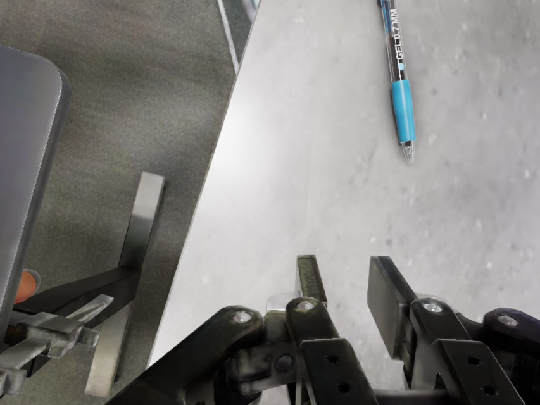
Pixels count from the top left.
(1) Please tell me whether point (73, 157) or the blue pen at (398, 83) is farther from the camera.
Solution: point (73, 157)
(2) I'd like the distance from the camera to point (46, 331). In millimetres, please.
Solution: 310 millimetres
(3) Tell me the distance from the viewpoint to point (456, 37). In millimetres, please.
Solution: 296 millimetres
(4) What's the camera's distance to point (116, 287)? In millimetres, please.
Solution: 897 millimetres
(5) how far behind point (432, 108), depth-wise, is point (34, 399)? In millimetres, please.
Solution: 874 millimetres
